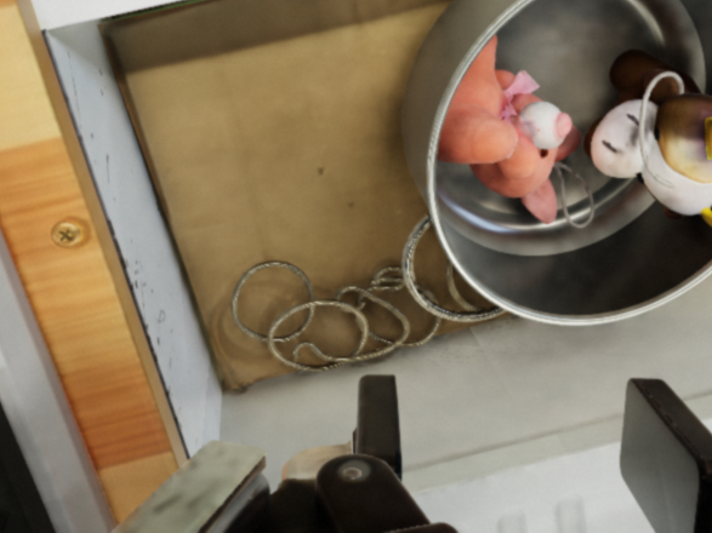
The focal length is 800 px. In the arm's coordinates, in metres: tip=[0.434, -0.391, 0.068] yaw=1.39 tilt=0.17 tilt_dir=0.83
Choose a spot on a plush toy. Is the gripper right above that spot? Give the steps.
Plush toy: at (658, 107)
Spot straight below the gripper: (388, 208)
Gap right in the picture ≈ 0.082 m
Gap up in the picture ≈ 0.045 m
Picture right, in the arm's axes = (cos(yaw), sin(yaw)) = (cos(1.39), sin(1.39)) = (0.180, 0.984)
Picture up, in the arm's axes = (-sin(yaw), cos(yaw)) = (-0.984, 0.180)
Move = gap right × picture right + gap up × picture up = 0.082 × (0.180, 0.984) + 0.045 × (-0.984, 0.180) = (-0.030, 0.089) m
Target = tip + move = (0.434, -0.391) + (-0.030, 0.089) = (0.404, -0.302) m
Length of the move = √((-0.030)² + 0.089²) = 0.094 m
Lined up (within 0.02 m)? 0.094 ≥ 0.02, so no
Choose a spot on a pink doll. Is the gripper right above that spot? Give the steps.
Pink doll: at (522, 159)
Spot straight below the gripper: (388, 208)
Gap right in the picture ≈ 0.033 m
Gap up in the picture ≈ 0.030 m
Picture right, in the arm's axes = (cos(yaw), sin(yaw)) = (cos(1.39), sin(1.39)) = (0.180, 0.984)
Picture up, in the arm's axes = (-sin(yaw), cos(yaw)) = (-0.984, 0.180)
Move = gap right × picture right + gap up × picture up = 0.033 × (0.180, 0.984) + 0.030 × (-0.984, 0.180) = (-0.024, 0.038) m
Target = tip + move = (0.434, -0.391) + (-0.024, 0.038) = (0.410, -0.353) m
Length of the move = √((-0.024)² + 0.038²) = 0.045 m
Lined up (within 0.02 m)? 0.045 ≥ 0.02, so no
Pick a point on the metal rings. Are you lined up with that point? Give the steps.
Metal rings: at (359, 349)
Spot straight below the gripper: (388, 208)
Gap right in the picture ≈ -0.011 m
Gap up in the picture ≈ -0.058 m
Picture right, in the arm's axes = (cos(yaw), sin(yaw)) = (cos(1.39), sin(1.39)) = (0.180, 0.984)
Picture up, in the arm's axes = (-sin(yaw), cos(yaw)) = (-0.984, 0.180)
Move = gap right × picture right + gap up × picture up = -0.011 × (0.180, 0.984) + (-0.058) × (-0.984, 0.180) = (0.055, -0.021) m
Target = tip + move = (0.434, -0.391) + (0.055, -0.021) = (0.489, -0.412) m
Length of the move = √(0.055² + (-0.021)²) = 0.059 m
Lined up (within 0.02 m)? 0.059 ≥ 0.02, so no
